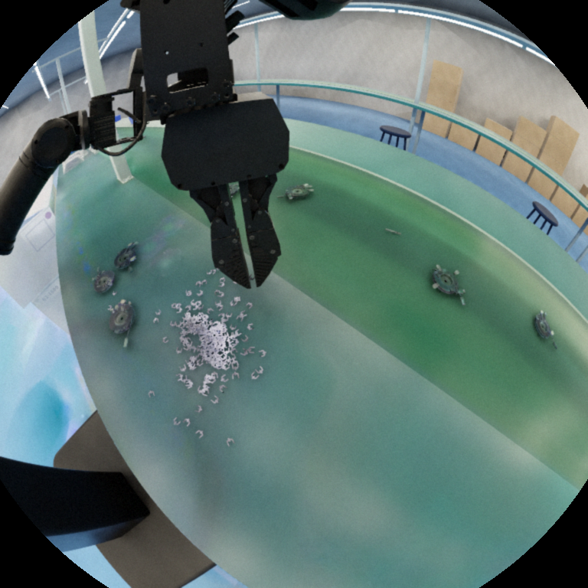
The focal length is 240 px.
the spot at (555, 250) depth value: 35.9 centimetres.
the spot at (387, 237) to the spot at (286, 408) depth separation: 14.0 centimetres.
distance from camera to the spot at (105, 249): 33.8 centimetres.
the spot at (171, 499) camera distance: 14.1 centimetres.
Distance (the spot at (164, 462), the spot at (387, 237)): 40.3 centimetres.
the spot at (353, 321) vs the spot at (164, 462) farther: The spot at (353, 321).
measured distance the spot at (105, 249) to the spot at (555, 250): 105.3 centimetres.
